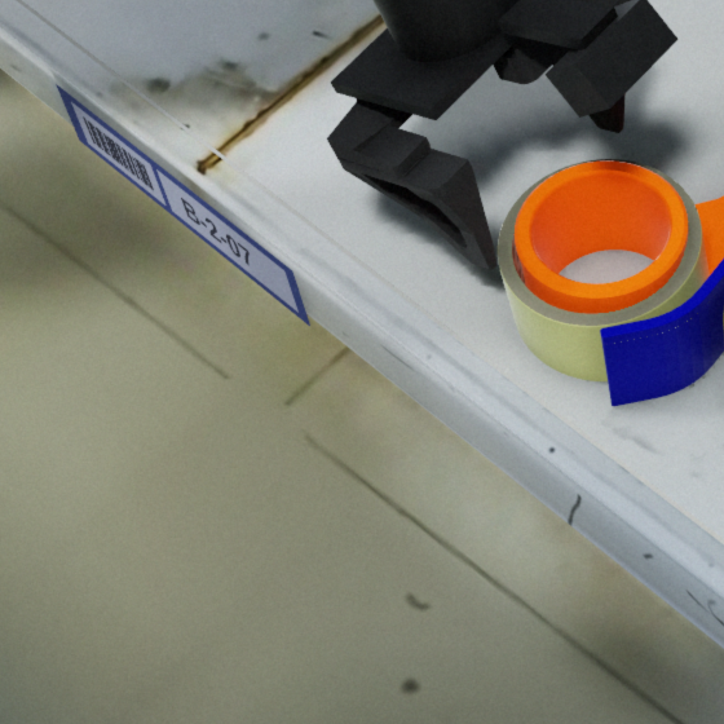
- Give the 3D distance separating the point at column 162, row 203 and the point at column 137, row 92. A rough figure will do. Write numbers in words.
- Six centimetres.
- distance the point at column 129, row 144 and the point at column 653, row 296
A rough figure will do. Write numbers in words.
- Thirty-one centimetres.
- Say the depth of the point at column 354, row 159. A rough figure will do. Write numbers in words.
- Ninety-three centimetres.
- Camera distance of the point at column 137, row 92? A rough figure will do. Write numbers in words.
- One hundred fourteen centimetres.
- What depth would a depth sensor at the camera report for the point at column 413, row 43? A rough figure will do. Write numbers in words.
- Ninety-one centimetres.
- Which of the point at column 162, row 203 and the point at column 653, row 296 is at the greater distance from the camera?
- The point at column 162, row 203.
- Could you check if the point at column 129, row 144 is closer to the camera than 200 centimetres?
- Yes.
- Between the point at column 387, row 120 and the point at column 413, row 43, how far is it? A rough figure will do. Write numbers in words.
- Four centimetres.
